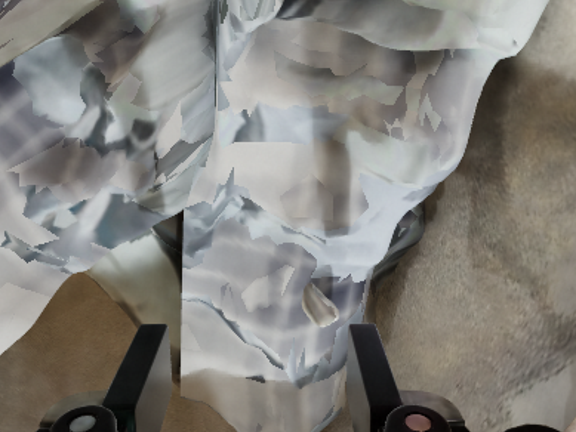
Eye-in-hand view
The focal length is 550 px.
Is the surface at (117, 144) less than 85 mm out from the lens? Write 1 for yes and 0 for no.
0
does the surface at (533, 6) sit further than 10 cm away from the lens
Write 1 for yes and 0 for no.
1
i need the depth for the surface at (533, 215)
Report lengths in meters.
0.155
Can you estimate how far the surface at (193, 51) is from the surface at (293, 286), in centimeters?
8.1
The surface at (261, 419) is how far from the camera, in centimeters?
21.1
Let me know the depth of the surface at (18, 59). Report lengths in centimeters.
15.8
